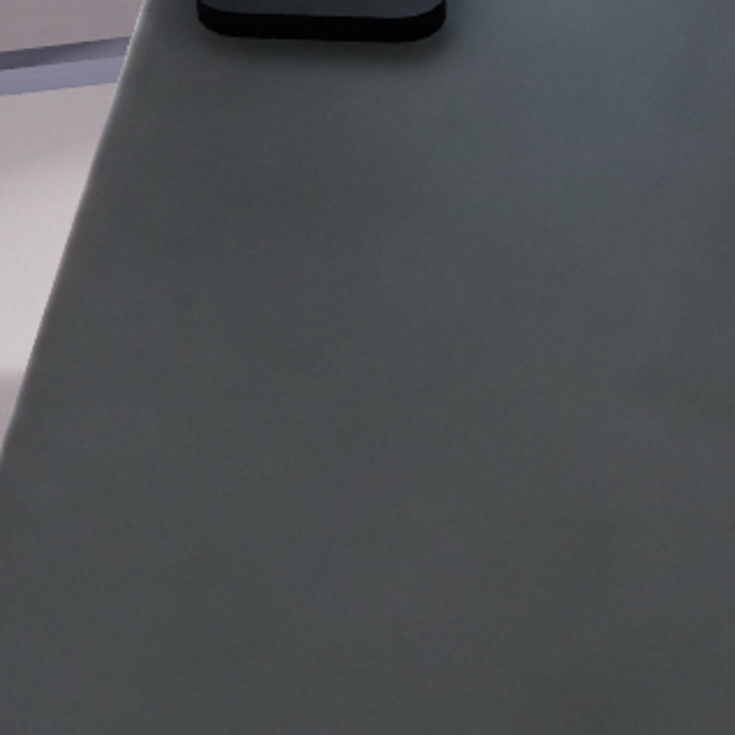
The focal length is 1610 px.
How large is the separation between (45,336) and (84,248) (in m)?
0.01

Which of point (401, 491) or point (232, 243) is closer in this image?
point (401, 491)

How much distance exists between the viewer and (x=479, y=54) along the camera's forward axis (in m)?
0.17

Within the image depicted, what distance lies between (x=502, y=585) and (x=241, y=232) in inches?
1.82

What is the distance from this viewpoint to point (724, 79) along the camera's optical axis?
162 mm

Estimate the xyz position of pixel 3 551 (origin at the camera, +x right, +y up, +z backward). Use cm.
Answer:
(-2.7, -1.4, -12.2)

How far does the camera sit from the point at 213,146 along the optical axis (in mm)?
156

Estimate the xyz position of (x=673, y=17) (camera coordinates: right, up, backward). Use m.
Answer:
(0.032, 0.037, -0.170)

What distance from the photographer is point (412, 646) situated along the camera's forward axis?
11.4cm

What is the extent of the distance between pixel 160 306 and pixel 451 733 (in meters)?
0.05

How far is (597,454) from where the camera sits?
0.13m

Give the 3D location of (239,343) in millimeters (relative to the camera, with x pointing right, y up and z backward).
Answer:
(-11, 2, -137)

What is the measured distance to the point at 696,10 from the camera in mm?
171

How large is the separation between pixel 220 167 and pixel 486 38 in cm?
3.3

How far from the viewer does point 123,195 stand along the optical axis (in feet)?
0.50

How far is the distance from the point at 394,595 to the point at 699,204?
5.3 centimetres

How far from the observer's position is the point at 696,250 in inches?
5.64

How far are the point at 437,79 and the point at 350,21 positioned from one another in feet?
0.04

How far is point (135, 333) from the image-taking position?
13.8 centimetres
